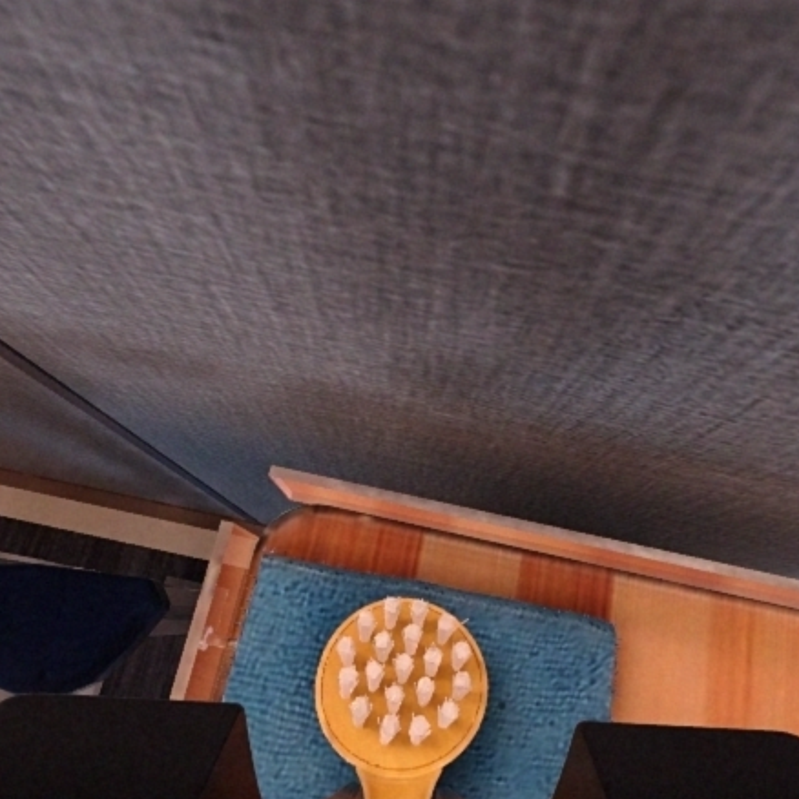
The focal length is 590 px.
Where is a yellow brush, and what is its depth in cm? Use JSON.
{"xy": [416, 721], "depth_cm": 12.2}
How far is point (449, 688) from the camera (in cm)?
14.0
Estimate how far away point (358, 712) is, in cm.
12.3
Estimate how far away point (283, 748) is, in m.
0.16
